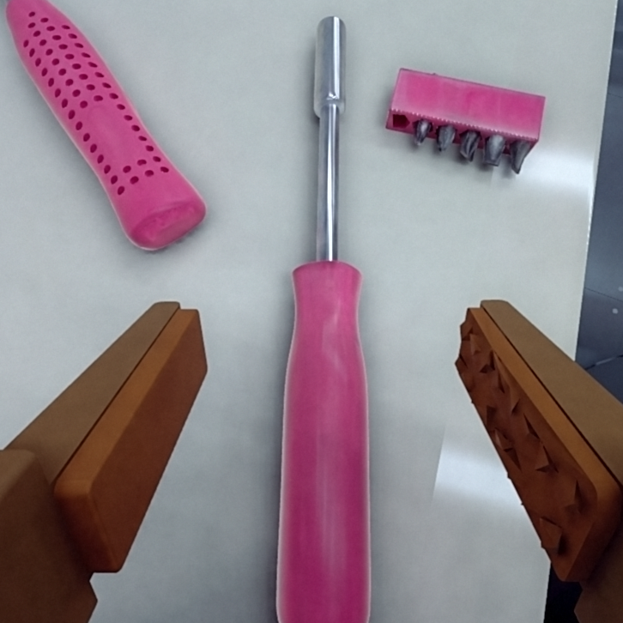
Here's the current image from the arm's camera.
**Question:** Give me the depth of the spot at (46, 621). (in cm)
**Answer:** The distance from the camera to the spot at (46, 621) is 3.4 cm.

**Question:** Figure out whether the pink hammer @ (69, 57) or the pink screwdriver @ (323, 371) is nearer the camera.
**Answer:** Of the pink hammer @ (69, 57) and the pink screwdriver @ (323, 371), the one nearer the lens is the pink screwdriver.

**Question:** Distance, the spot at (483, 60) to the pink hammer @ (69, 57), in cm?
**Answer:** A straight line from the spot at (483, 60) to the pink hammer @ (69, 57) would be 13.5 cm long.

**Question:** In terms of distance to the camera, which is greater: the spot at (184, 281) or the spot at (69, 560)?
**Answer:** Comparing the spot at (69, 560) and the spot at (184, 281), the more distant object is the spot at (184, 281).

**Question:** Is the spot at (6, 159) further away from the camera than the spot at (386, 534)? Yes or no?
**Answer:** yes

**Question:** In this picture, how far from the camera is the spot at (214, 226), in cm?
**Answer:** The estimated depth of the spot at (214, 226) from the camera is 13.0 cm.

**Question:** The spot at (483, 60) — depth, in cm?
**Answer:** Seen from the camera, the spot at (483, 60) lies at a depth of 14.1 cm.

